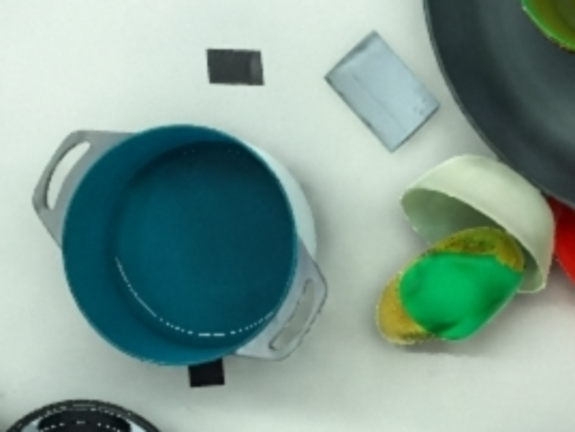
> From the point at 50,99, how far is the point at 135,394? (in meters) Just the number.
0.16
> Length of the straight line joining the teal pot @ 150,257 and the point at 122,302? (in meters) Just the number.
0.03
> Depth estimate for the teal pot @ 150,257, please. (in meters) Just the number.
1.31
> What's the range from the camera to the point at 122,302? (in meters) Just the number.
1.30
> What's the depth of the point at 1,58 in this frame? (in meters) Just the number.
1.33
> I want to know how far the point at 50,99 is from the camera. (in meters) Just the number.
1.32
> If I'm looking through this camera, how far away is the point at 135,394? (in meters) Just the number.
1.31
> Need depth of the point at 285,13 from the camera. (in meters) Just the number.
1.30
